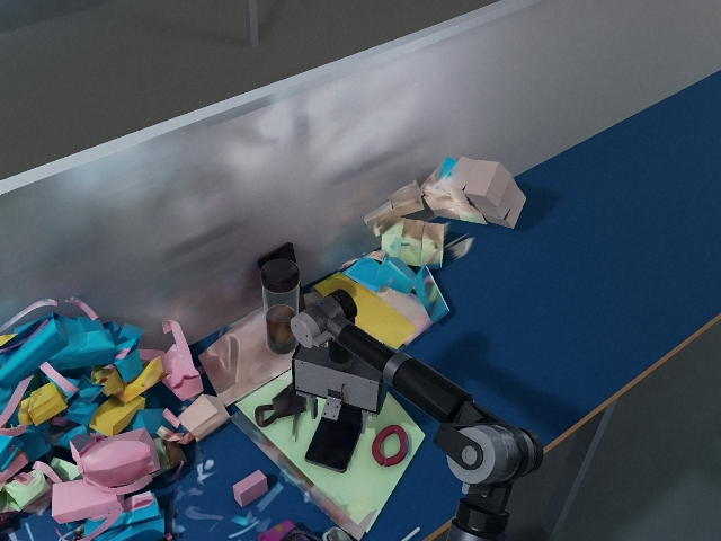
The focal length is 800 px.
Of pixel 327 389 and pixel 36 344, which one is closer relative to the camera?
pixel 36 344

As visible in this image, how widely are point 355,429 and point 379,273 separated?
13.75 inches

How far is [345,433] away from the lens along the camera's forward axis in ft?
4.668

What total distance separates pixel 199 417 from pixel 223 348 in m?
0.199

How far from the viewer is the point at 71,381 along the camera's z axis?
1250 mm

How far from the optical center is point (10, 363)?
1.189 m

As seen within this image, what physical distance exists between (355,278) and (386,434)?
0.385 m

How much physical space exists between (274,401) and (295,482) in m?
0.165

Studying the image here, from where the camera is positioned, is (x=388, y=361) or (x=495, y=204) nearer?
(x=388, y=361)

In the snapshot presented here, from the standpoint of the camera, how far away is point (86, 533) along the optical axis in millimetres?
1247

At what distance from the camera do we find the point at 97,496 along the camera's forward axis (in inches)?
49.31

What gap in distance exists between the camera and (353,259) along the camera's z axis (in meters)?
1.681

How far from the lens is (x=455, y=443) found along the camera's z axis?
0.878m

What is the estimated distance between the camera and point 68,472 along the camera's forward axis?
132.6cm

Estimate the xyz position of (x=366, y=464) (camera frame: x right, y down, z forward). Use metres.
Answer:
(0.011, 0.338, 1.390)

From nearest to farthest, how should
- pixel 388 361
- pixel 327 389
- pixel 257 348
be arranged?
pixel 388 361
pixel 327 389
pixel 257 348

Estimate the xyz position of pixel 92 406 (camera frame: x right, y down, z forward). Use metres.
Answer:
(-0.432, 0.219, 1.291)

